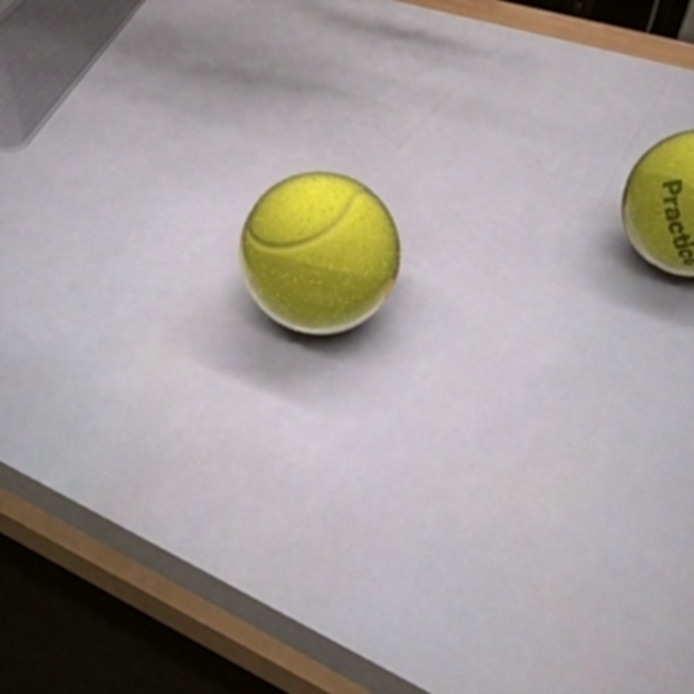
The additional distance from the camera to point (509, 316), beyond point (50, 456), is 7.0 centimetres.
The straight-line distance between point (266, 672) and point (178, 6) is 51.1 centimetres.
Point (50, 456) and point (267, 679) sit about 11.2 centimetres from each other.
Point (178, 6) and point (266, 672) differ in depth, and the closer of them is point (266, 672).
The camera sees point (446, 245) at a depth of 40.3 centimetres.
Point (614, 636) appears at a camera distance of 25.4 centimetres.
